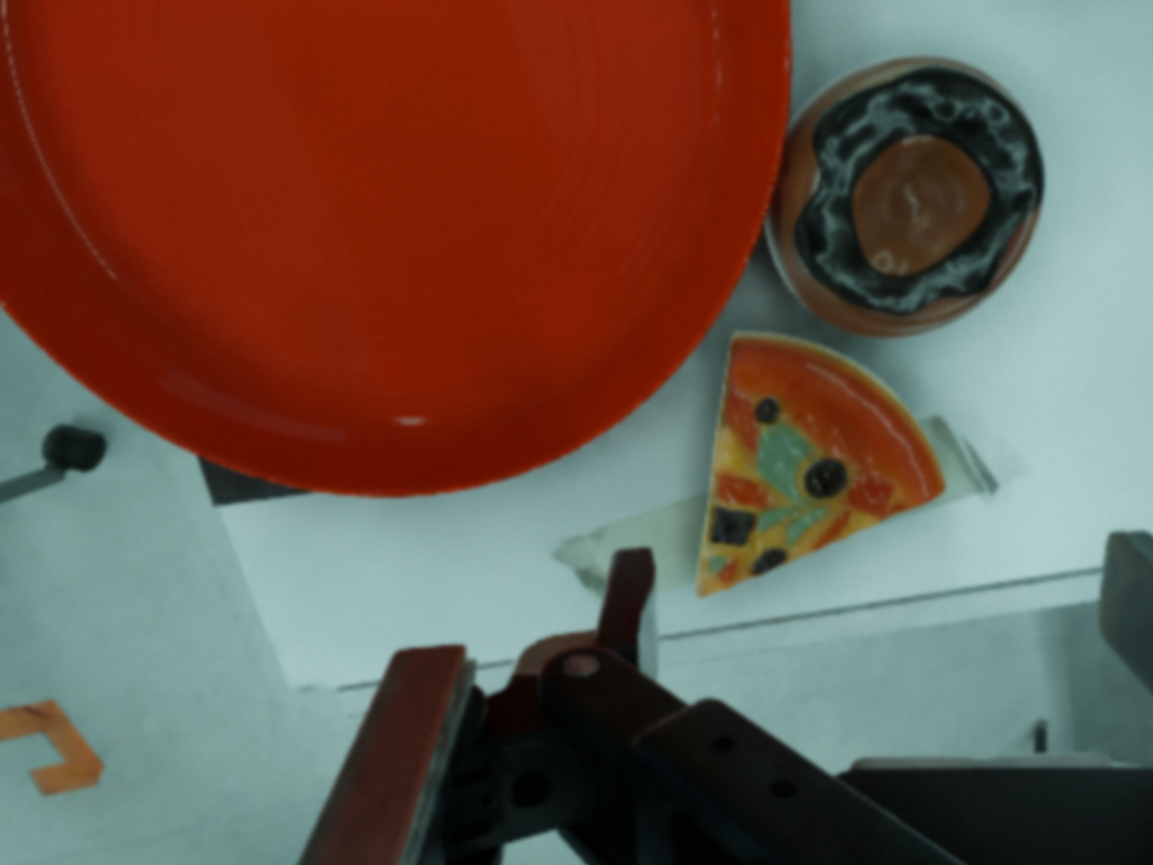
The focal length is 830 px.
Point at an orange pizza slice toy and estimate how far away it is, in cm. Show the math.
Location: (811, 443)
Opposite edges: (713, 462), (942, 492)
Span in pixels = √((942 − 713)² + (492 − 462)²) = 231 px
Real span ≈ 5.6 cm
Distance from the camera = focal length × real span / span in pixels = 830 × 5.6 / 231 = 20.1 cm
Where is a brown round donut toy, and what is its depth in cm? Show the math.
Location: (876, 213)
Opposite edges: (873, 337), (941, 57)
Span in pixels = √((941 − 873)² + (337 − 57)²) = 288 px
Real span ≈ 5.7 cm
Distance from the camera = focal length × real span / span in pixels = 830 × 5.7 / 288 = 16.4 cm
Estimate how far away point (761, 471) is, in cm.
19.9
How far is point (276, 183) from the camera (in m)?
0.189
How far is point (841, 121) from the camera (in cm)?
16.5
